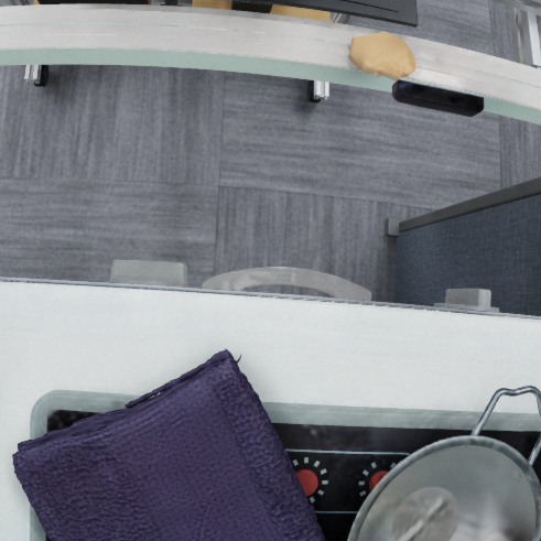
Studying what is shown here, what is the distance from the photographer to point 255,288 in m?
0.886

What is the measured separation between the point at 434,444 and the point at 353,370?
5.0 cm

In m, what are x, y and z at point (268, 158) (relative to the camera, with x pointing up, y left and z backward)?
(0.179, 0.001, -0.900)

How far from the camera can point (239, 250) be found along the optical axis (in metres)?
0.885

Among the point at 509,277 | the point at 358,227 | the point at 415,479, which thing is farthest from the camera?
the point at 358,227

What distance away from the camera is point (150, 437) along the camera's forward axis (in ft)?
0.687

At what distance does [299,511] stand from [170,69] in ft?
2.654

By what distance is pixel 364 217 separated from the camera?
36.27 inches

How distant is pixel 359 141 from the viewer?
3.041ft

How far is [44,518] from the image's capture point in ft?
0.655

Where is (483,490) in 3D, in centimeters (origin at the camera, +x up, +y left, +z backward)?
(-10.1, -10.5, -24.5)

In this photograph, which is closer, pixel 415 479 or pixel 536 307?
pixel 415 479

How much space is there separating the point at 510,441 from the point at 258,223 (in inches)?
26.41

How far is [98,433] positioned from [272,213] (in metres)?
0.710

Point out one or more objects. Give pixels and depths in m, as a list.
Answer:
- oven door handle (343,289): 0.400 m
- folded purple towel (209,531): 0.210 m

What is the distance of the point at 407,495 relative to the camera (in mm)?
243

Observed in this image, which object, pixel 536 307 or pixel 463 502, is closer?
pixel 463 502

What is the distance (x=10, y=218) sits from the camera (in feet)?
2.719
